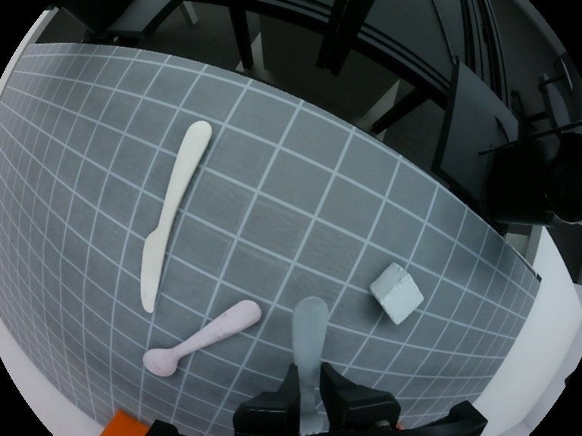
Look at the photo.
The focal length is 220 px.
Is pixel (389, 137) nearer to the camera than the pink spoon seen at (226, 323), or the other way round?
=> Looking at the pink spoon seen at (226, 323) and pixel (389, 137), what sits nearer the lens is the pink spoon seen at (226, 323).
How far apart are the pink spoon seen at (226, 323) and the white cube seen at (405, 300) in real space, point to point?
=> The distance of the pink spoon seen at (226, 323) from the white cube seen at (405, 300) is about 14.3cm.
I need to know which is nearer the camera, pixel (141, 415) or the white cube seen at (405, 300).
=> In this photo, of pixel (141, 415) and the white cube seen at (405, 300), the one closer to the camera is the white cube seen at (405, 300).
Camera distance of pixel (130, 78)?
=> The camera sees pixel (130, 78) at a depth of 15.2cm.
